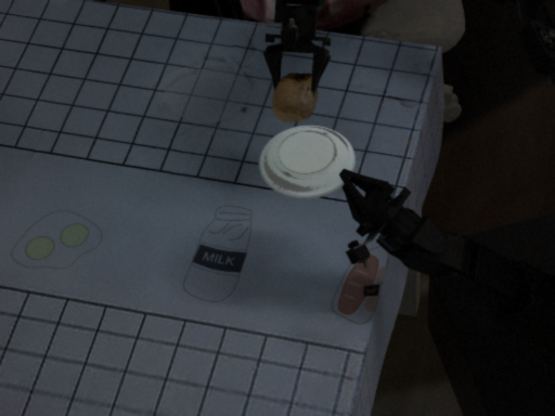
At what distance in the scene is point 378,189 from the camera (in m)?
2.646

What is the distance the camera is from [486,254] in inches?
106.46

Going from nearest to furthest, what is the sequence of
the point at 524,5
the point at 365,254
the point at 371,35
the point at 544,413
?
1. the point at 365,254
2. the point at 524,5
3. the point at 544,413
4. the point at 371,35

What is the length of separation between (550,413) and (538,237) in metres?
0.430

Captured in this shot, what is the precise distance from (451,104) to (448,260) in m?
1.375

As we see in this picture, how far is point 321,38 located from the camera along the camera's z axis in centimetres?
272.9

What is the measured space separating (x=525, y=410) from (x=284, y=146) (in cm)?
87.1

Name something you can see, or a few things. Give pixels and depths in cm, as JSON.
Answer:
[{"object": "white plate", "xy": [323, 153], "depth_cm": 265.5}]

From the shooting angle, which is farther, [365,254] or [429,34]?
[429,34]

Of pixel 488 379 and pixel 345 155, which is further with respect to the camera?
pixel 488 379

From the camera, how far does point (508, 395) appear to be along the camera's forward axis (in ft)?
10.624

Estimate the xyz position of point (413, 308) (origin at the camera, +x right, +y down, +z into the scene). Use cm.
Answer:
(29.9, 22.0, 364.5)

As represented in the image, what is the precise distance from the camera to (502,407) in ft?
10.571

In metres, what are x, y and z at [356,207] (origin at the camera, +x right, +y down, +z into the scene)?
(0.125, -0.001, 2.642)

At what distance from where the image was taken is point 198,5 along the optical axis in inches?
146.12

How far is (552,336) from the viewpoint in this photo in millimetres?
2774

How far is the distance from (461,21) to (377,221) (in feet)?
3.686

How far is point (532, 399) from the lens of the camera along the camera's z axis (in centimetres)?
323.1
